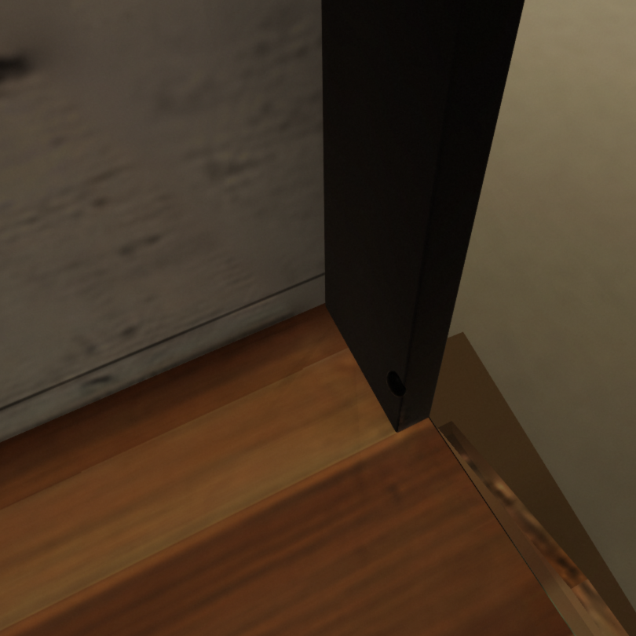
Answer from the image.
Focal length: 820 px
the surface at (183, 247) rearward offset from the surface at (124, 26) (cm): 5.2
the surface at (279, 319) rearward offset from the surface at (77, 323) (cm): 4.0
the surface at (382, 422) rearward offset from the surface at (53, 153) (cm): 6.6
the surface at (343, 575) z distance from camera (cm): 19.6
the surface at (382, 422) ↔ the surface at (53, 153) distance (cm): 10.9
